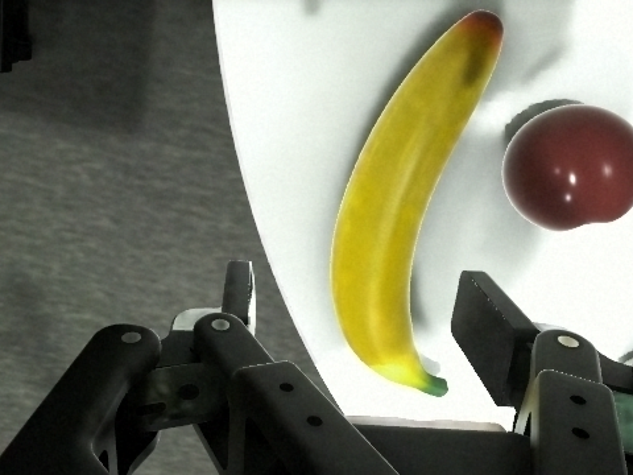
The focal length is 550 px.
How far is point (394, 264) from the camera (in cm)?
24.6
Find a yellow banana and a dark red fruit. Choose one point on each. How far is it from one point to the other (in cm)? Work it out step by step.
Yellow banana: pixel (427, 107), depth: about 22.7 cm
Dark red fruit: pixel (595, 153), depth: about 21.4 cm
Gap across the image: about 6.4 cm
Depth gap = 22.7 - 21.4 = 1.3 cm
Straight-line distance = sqrt(gap across the image^2 + depth gap^2) = sqrt(6.4^2 + 1.3^2) = 6.5 cm
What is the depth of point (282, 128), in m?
0.265
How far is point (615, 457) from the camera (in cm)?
8.2
